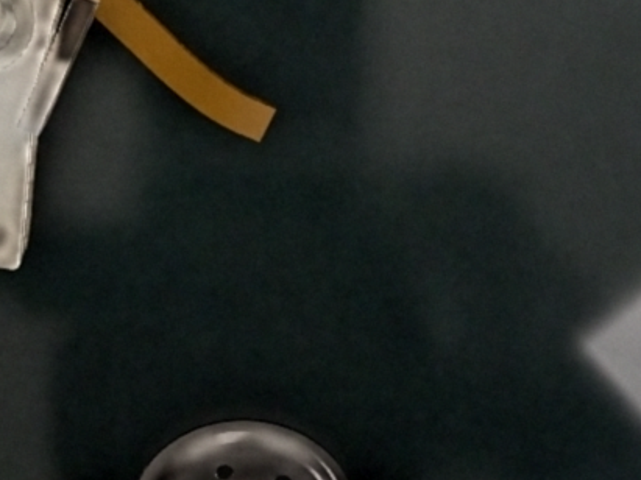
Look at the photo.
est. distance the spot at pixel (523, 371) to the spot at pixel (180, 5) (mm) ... 51
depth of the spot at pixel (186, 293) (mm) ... 109
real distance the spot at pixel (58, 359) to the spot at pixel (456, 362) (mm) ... 40
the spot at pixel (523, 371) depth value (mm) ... 114
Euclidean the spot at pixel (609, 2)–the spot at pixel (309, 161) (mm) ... 31
